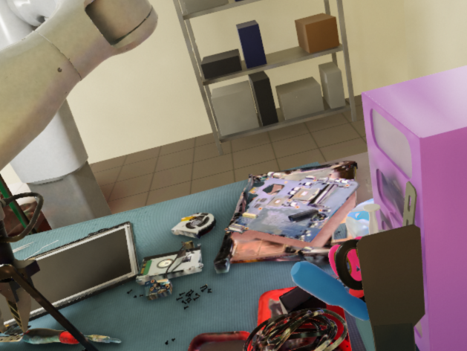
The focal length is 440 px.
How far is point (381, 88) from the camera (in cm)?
47.2
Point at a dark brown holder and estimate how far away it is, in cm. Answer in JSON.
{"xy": [393, 265], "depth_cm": 40.1}
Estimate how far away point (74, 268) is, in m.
0.817
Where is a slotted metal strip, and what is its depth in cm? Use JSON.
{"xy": [412, 190], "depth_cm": 38.3}
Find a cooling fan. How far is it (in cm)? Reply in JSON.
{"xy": [191, 229], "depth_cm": 84.3}
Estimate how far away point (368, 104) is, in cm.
45.8
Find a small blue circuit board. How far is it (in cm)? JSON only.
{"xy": [165, 287], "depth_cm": 69.8}
